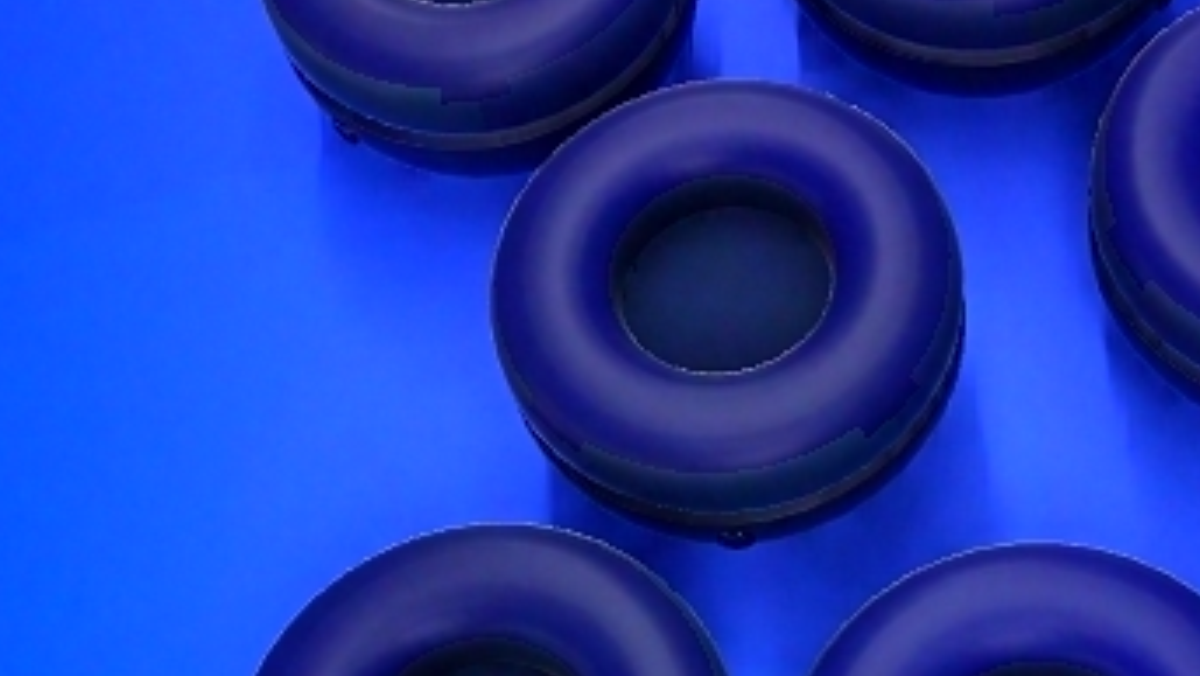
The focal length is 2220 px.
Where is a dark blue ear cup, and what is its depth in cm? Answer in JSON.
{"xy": [823, 316], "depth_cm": 36.7}
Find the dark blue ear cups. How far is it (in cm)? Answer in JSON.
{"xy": [393, 8], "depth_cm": 39.4}
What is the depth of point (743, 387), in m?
0.359
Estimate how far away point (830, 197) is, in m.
0.373
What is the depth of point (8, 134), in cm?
44.4
